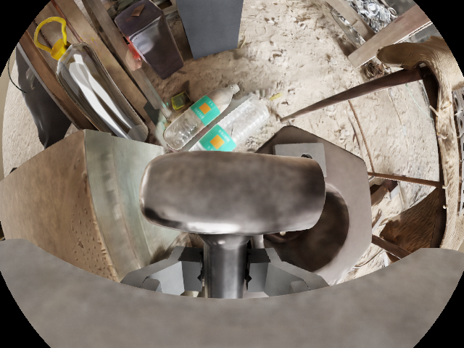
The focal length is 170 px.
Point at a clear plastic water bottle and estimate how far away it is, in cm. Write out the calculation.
Position in the image: (254, 113)
Edges: (221, 119), (241, 141)
Apparent size = √((241 − 221)² + (141 − 119)²) = 30 px
Physical size ≈ 7.2 cm
Distance = focal length × physical size ÷ apparent size = 170 × 7.2 ÷ 30 = 40.8 cm
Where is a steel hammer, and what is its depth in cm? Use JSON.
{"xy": [281, 197], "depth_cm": 6.0}
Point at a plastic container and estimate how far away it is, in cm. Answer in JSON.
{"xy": [154, 51], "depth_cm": 30.4}
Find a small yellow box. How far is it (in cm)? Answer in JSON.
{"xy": [178, 103], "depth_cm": 43.6}
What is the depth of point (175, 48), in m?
0.345
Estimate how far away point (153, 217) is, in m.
0.065
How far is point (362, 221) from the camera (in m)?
0.117
